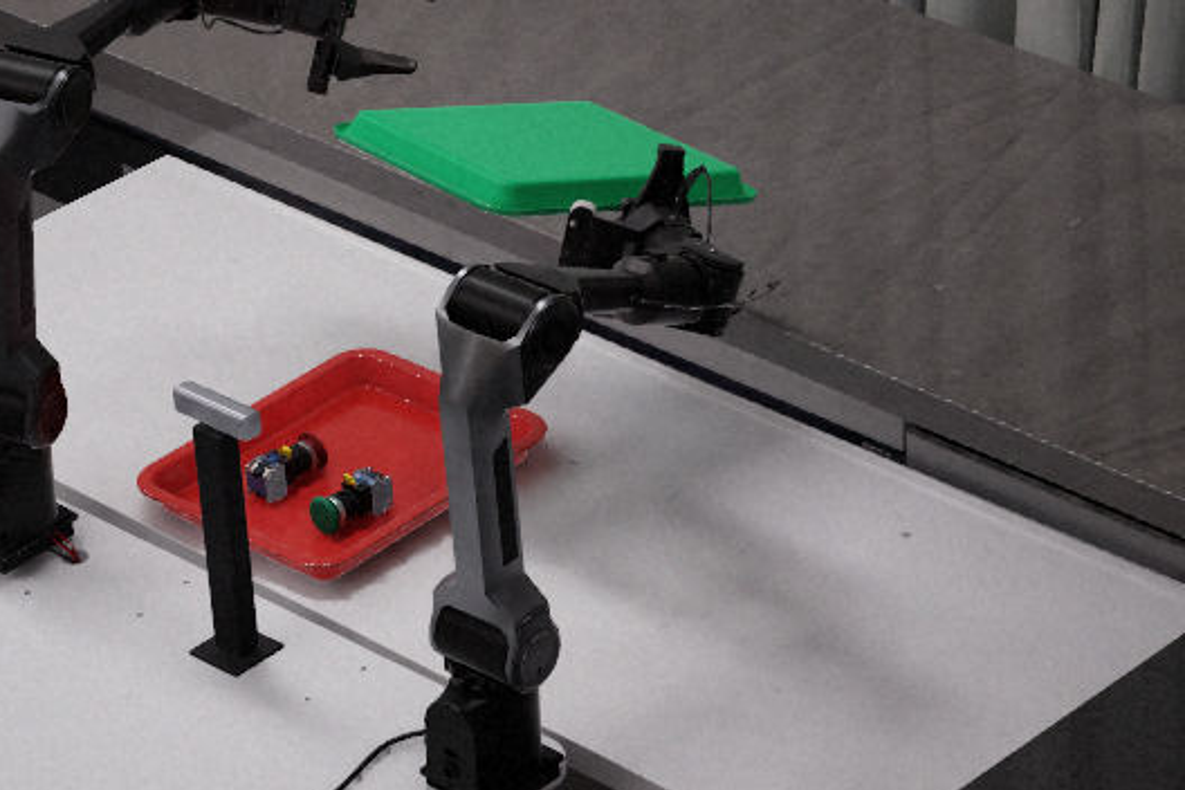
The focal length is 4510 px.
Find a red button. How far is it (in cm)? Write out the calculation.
Position in the image: (277, 476)
Endpoints: (246, 487), (327, 449)
Size in the image = √((327 − 246)² + (487 − 449)²) = 89 px
Actual size ≈ 8.3 cm
Depth = focal length × actual size / size in the image = 4510 × 8.3 / 89 = 420.6 cm
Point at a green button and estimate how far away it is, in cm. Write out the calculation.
Position in the image: (353, 492)
Endpoints: (310, 517), (392, 481)
Size in the image = √((392 − 310)² + (517 − 481)²) = 90 px
Actual size ≈ 8.3 cm
Depth = focal length × actual size / size in the image = 4510 × 8.3 / 90 = 415.9 cm
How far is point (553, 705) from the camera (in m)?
3.798
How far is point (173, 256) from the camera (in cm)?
451.6
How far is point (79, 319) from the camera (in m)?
4.418
